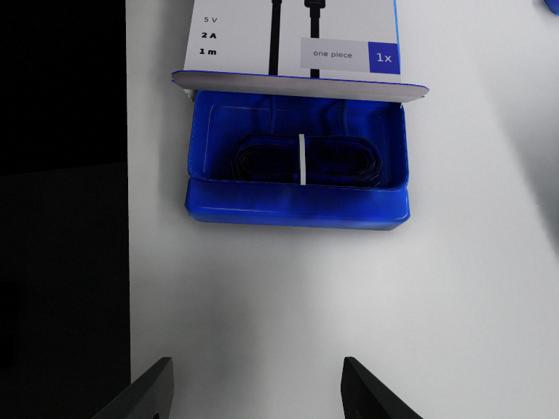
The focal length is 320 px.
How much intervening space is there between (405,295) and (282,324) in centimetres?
5.6

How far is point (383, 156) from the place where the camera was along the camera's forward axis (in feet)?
0.521

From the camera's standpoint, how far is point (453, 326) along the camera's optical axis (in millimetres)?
138

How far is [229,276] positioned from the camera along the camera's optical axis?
0.459ft

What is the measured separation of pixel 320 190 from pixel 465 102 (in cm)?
10.7

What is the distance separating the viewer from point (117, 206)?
0.652 metres

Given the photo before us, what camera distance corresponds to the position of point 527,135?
170mm

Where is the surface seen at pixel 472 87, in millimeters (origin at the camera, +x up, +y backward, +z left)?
(69, -179, -110)

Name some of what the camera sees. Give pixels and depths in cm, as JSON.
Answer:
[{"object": "black cable coil", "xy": [259, 152], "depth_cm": 14.6}]

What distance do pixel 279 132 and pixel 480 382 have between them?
142 mm

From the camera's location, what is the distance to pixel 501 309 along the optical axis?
0.141 m

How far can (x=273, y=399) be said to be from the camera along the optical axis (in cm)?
12.6

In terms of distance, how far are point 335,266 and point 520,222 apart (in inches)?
3.76

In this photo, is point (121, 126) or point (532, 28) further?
point (121, 126)

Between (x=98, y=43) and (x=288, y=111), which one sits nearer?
(x=288, y=111)

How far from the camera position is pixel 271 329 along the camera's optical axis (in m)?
0.134

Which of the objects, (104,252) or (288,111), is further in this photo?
(104,252)

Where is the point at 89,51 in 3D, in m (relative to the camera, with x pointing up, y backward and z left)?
(0.537, -1.068, 0.645)
